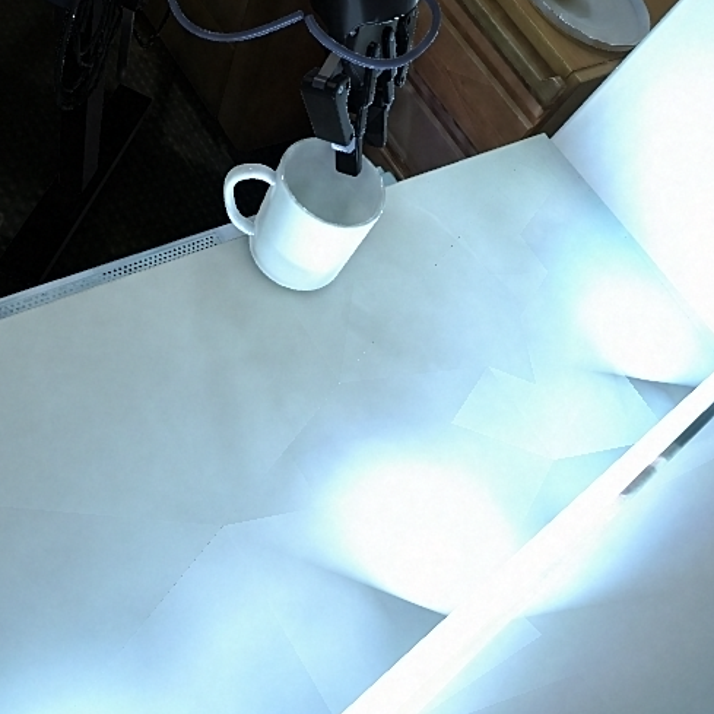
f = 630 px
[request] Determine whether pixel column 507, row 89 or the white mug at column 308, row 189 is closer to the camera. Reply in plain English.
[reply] Pixel column 507, row 89 and the white mug at column 308, row 189 differ in depth, and the closer of them is the white mug at column 308, row 189.
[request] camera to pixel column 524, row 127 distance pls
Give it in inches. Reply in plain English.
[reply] Measured from the camera, pixel column 524, row 127 is 42.8 in away.
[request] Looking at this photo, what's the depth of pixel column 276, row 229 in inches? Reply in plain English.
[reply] Looking through the camera, pixel column 276, row 229 is about 20.5 in away.
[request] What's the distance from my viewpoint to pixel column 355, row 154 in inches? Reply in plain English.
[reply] From the lens, pixel column 355, row 154 is about 20.0 in away.
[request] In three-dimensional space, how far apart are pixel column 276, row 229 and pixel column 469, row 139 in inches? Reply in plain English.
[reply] As the crow flies, pixel column 276, row 229 to pixel column 469, row 139 is 30.7 in.
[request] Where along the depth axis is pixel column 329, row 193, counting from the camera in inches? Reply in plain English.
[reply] The image puts pixel column 329, row 193 at a depth of 22.9 in.
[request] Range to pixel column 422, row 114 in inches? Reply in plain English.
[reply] The image puts pixel column 422, row 114 at a depth of 48.7 in.
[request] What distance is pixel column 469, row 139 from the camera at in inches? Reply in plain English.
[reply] Pixel column 469, row 139 appears at a camera distance of 46.8 in.
